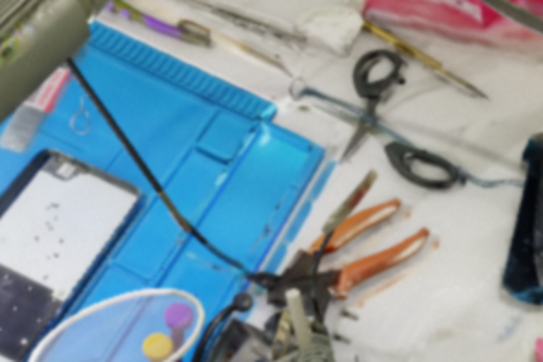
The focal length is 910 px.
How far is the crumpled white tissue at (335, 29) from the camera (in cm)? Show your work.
Physical span ~ 4.9 cm
Edges: (300, 15), (357, 38)
Span in pixels = sqrt((357 - 300)**2 + (38 - 15)**2) = 61 px
Depth = focal length * physical span / span in pixels = 910 * 4.9 / 61 = 73.1 cm
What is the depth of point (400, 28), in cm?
73.5
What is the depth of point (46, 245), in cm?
57.7
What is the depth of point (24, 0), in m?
0.382
